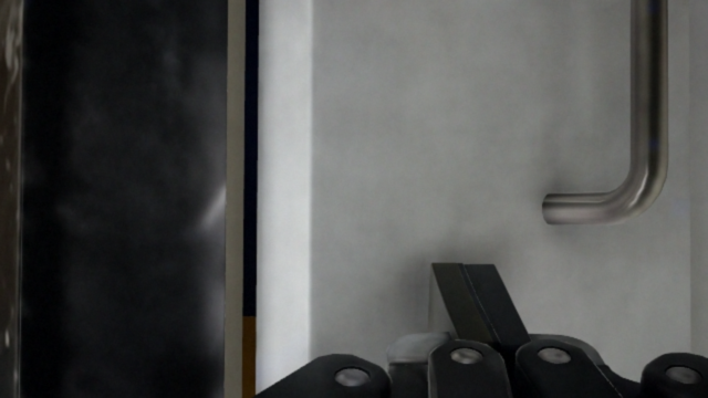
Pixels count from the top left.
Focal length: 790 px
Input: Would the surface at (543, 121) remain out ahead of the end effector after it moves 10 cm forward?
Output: no
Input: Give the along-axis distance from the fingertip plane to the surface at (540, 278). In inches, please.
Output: 1.2
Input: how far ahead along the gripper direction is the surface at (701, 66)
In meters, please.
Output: 0.150
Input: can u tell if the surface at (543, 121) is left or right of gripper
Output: right
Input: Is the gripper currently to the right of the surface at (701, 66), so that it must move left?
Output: no
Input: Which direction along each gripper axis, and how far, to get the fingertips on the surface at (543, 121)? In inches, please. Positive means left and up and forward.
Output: [-1.1, 1.2, 1.7]
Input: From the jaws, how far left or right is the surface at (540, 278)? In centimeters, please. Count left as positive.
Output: -2.6
